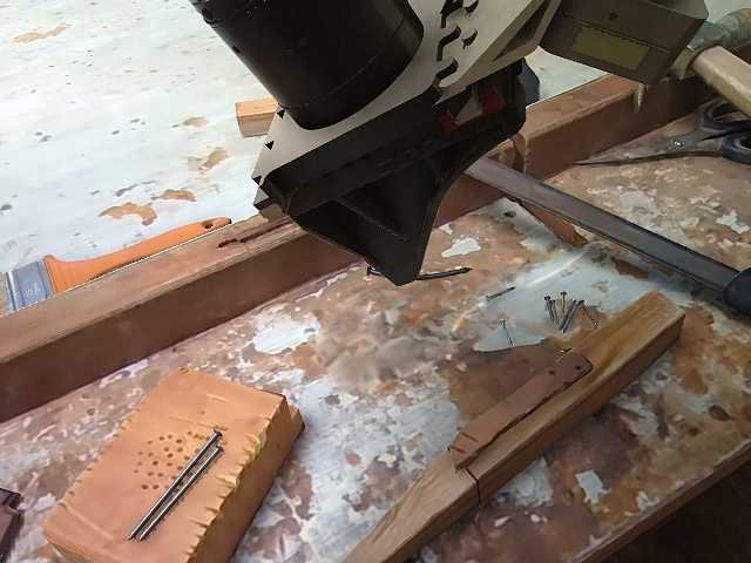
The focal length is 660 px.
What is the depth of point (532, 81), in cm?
57.1
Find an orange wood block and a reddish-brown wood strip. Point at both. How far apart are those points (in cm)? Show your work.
Orange wood block: pixel (227, 519), depth ≈ 30.0 cm
Reddish-brown wood strip: pixel (486, 427), depth ≈ 31.6 cm
Offset in the image plane ≈ 12.6 cm
Depth offset = 31.6 - 30.0 = 1.6 cm
Distance = √(offset in the image plane² + depth offset²) = √(12.6² + 1.6²) = 12.7 cm
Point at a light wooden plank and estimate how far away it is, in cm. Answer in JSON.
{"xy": [410, 531], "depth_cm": 29.1}
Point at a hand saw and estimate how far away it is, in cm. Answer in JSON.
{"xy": [577, 215], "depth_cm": 41.8}
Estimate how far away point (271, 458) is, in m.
0.333
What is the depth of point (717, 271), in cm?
39.2
